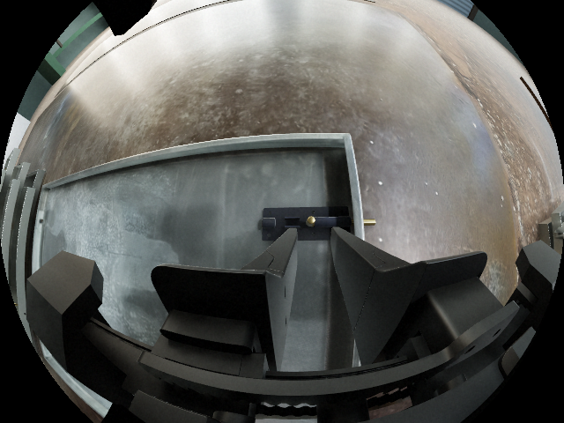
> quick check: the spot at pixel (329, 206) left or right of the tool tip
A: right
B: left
A
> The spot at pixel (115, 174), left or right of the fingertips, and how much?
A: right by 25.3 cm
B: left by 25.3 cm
B
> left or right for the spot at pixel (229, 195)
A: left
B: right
A
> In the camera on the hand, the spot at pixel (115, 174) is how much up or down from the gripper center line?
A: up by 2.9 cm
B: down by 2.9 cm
A
